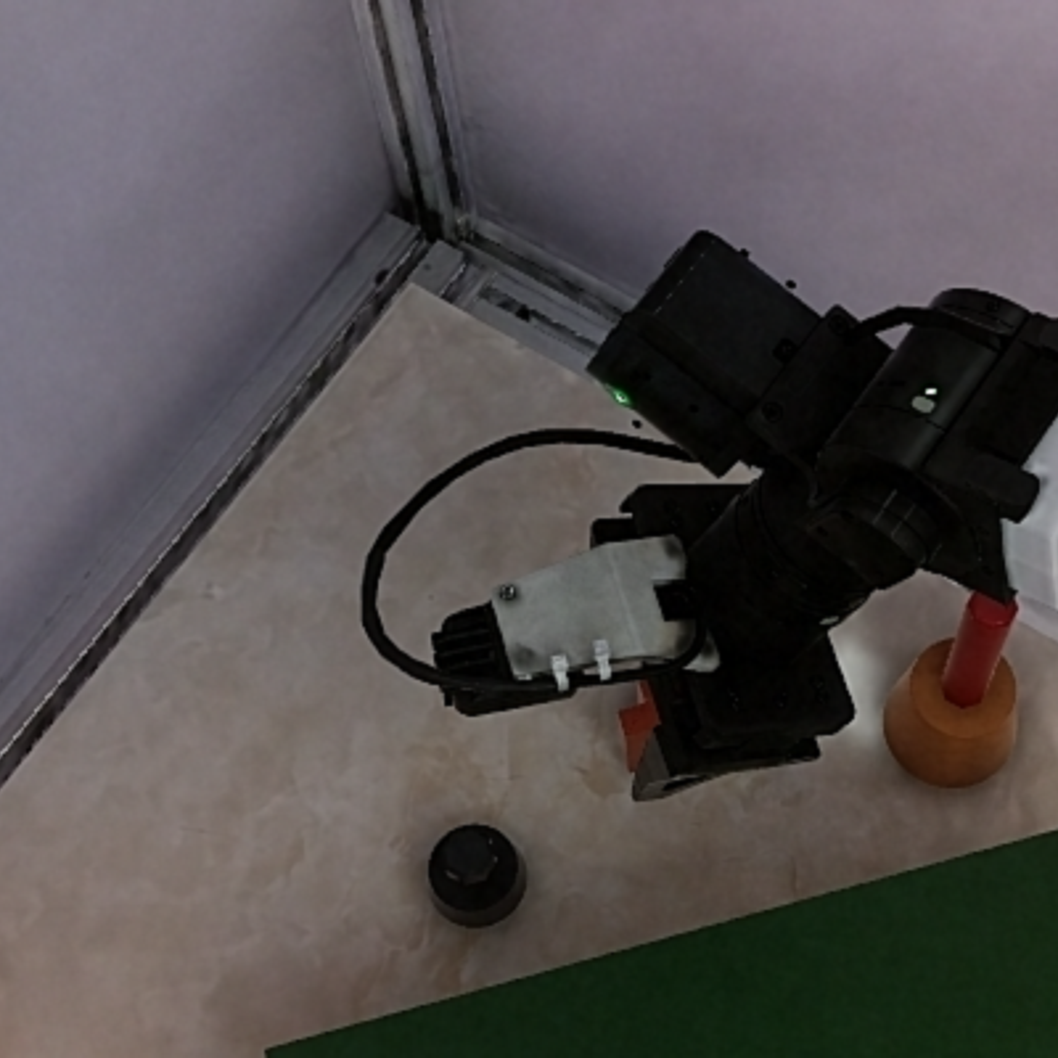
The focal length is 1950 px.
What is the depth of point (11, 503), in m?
0.885
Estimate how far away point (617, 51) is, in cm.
89.9
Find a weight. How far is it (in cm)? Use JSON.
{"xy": [469, 874], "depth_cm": 84.8}
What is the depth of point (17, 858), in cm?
89.4
